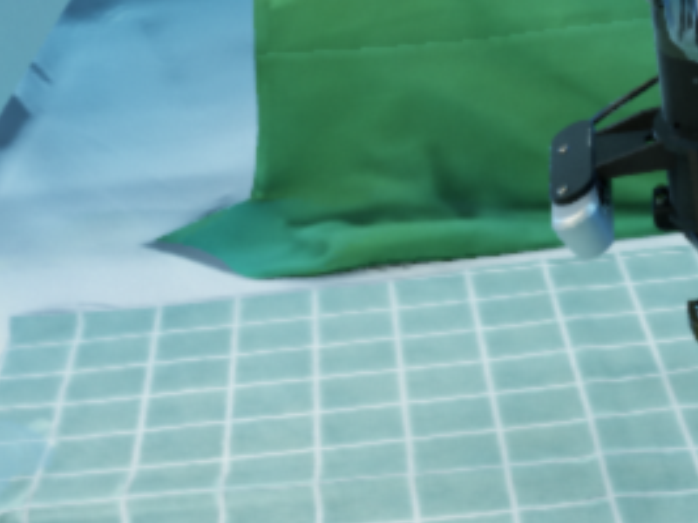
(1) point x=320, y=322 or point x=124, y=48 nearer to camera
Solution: Point x=320, y=322
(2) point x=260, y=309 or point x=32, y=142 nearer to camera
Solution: Point x=260, y=309
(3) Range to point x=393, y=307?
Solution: 1081 mm
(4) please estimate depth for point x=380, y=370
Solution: 1010 mm
